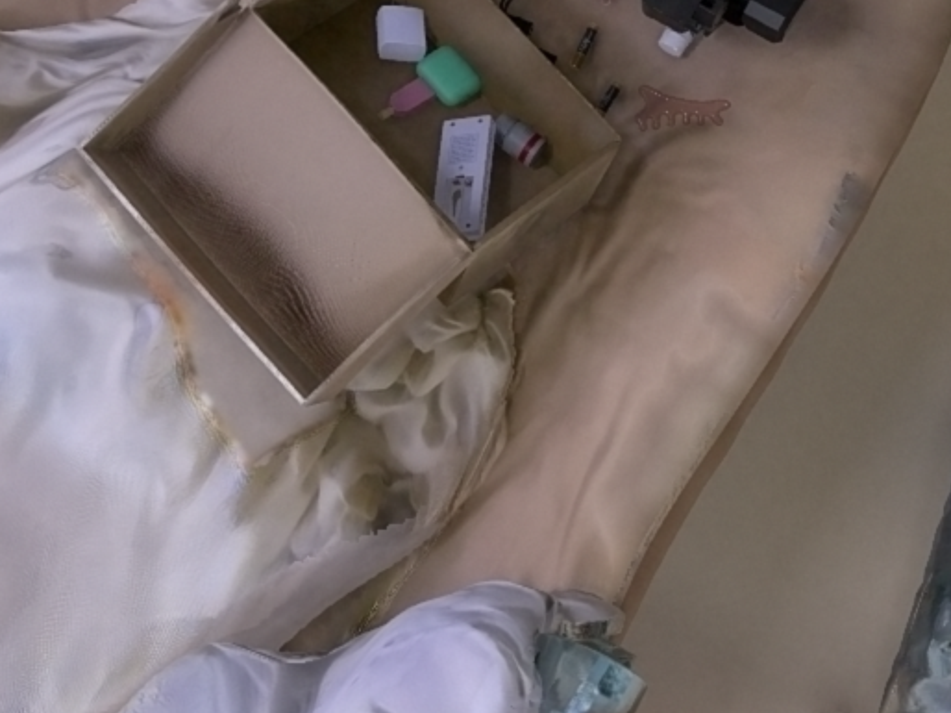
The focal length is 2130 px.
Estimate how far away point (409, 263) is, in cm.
176.4
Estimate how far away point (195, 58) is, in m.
1.806
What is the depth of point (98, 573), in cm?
173.4
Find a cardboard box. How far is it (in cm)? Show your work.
Position in the image: (317, 269)
Opposite edges: (196, 288), (504, 14)
Span in the image = √((504 − 196)² + (288 − 14)²) = 412 px
Real span ≈ 37.3 cm
Depth = focal length × real span / span in the image = 2130 × 37.3 / 412 = 192.8 cm
